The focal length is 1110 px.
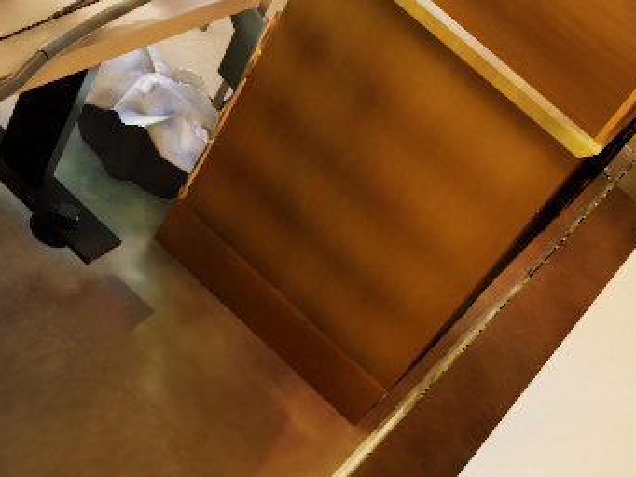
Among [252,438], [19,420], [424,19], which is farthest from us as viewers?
[252,438]

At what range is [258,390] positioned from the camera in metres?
2.058

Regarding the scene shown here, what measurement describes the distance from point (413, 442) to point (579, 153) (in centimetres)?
77.7

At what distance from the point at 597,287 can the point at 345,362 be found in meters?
0.932

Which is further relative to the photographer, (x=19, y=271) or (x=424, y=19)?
(x=19, y=271)

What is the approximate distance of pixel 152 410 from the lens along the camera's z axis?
193.3cm

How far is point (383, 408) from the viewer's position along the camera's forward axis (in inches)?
84.90

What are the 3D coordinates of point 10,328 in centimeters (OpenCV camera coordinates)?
(-51.9, 15.2, 192.1)

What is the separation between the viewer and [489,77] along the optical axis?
1616mm

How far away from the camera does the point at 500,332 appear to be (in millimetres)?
2447

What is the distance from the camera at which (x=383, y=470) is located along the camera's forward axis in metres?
2.059

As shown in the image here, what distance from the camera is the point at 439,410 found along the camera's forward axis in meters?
2.215

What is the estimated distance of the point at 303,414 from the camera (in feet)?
6.775

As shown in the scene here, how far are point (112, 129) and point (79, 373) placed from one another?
510 millimetres

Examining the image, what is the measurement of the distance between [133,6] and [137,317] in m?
0.862

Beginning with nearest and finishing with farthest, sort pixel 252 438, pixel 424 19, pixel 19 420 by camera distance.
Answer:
pixel 424 19 < pixel 19 420 < pixel 252 438

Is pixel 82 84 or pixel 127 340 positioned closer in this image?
pixel 82 84

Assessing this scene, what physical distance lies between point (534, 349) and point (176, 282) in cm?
83.4

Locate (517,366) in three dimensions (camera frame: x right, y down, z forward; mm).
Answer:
(435, 279, 2399)

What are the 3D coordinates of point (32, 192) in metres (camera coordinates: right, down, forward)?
(-0.517, -0.084, 2.047)

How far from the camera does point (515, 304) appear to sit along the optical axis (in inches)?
99.67

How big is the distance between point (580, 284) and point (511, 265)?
0.202m
